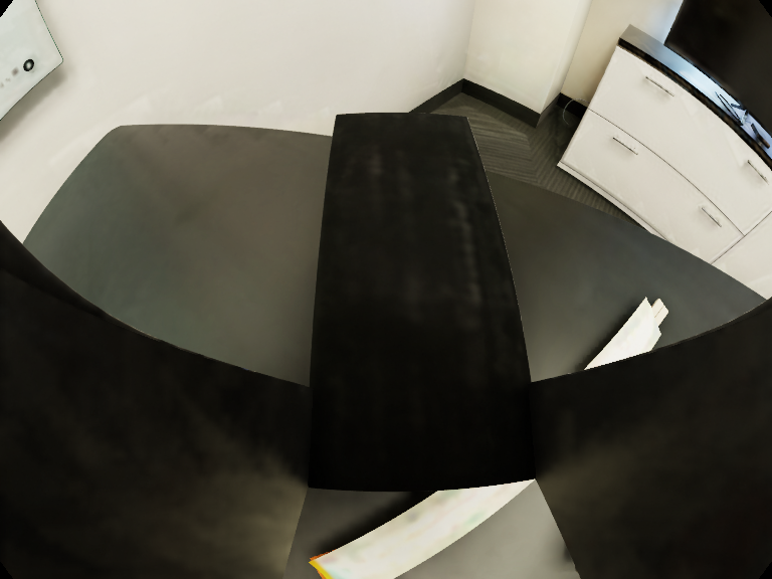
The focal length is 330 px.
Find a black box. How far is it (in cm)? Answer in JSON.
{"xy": [417, 193], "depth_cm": 9.6}
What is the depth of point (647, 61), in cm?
69.1
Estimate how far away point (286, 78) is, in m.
0.753
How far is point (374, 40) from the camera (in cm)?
89.0
